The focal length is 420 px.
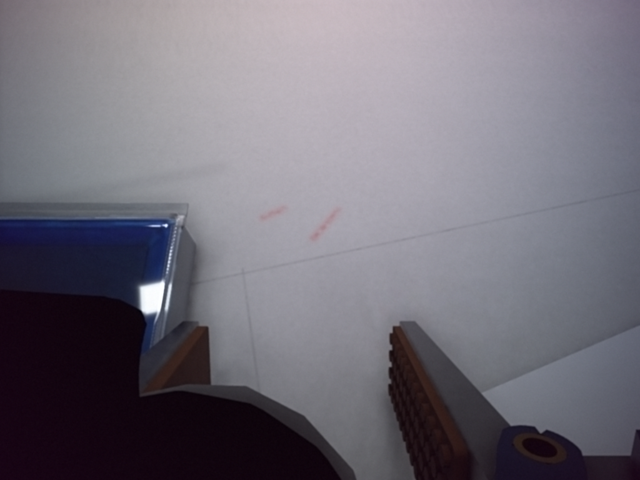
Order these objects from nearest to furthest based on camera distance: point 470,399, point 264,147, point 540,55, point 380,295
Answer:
point 470,399 < point 380,295 < point 264,147 < point 540,55

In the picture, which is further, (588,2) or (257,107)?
(588,2)

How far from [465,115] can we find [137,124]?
132 mm

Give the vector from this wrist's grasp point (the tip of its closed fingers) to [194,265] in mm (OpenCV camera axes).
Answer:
(-37, -24, 26)

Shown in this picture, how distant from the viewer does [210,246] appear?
0.483ft

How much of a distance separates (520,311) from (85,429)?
0.140 m

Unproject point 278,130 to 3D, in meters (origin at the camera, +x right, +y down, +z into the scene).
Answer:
(-0.017, -0.044, 0.169)

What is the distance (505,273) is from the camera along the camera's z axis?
0.468ft

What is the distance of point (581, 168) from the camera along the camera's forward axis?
16.1 cm

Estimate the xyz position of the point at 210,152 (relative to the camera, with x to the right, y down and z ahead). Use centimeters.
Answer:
(-4.2, -3.4, 16.5)

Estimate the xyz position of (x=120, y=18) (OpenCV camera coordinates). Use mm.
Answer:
(-93, -103, 198)

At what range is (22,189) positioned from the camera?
0.516 ft

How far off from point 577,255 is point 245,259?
0.374 ft

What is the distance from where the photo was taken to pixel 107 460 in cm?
2.1

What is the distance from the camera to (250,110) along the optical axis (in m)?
0.173

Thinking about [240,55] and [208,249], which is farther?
[240,55]

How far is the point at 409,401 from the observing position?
8.8 cm

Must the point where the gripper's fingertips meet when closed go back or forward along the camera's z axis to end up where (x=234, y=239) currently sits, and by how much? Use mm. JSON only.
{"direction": "forward", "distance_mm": 30}

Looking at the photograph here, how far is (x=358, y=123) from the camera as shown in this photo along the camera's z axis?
0.559 feet

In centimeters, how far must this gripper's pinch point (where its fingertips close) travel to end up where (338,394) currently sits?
1.9

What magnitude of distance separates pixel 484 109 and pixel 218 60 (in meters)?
0.115

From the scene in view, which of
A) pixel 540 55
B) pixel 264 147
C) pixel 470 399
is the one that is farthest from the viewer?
pixel 540 55

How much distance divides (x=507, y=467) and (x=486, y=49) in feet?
0.609

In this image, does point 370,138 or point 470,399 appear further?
point 370,138

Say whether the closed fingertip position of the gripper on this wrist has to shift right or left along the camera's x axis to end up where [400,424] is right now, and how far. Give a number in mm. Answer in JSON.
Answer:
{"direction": "right", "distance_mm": 24}

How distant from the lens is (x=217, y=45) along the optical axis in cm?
19.0
